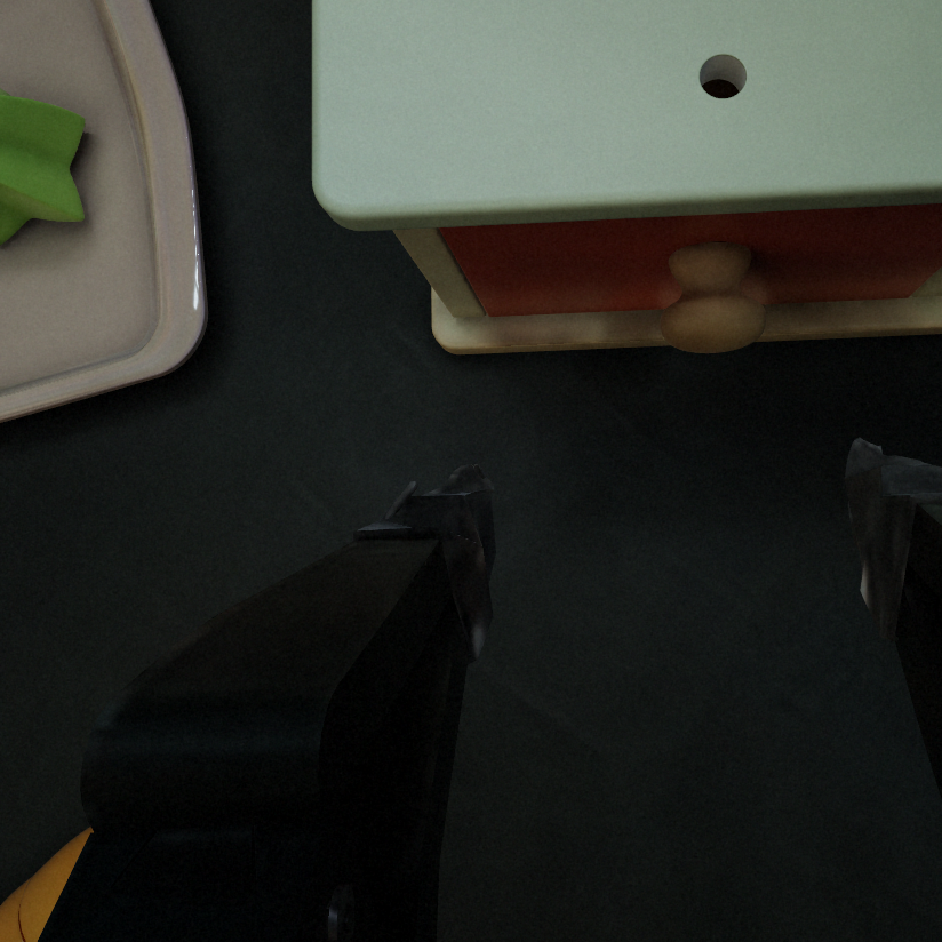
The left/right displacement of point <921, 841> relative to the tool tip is 8 centimeters right.
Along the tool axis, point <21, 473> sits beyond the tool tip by 10 centimeters.
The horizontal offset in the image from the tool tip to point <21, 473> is 18 centimeters left.
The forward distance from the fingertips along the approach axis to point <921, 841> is 2 centimeters.
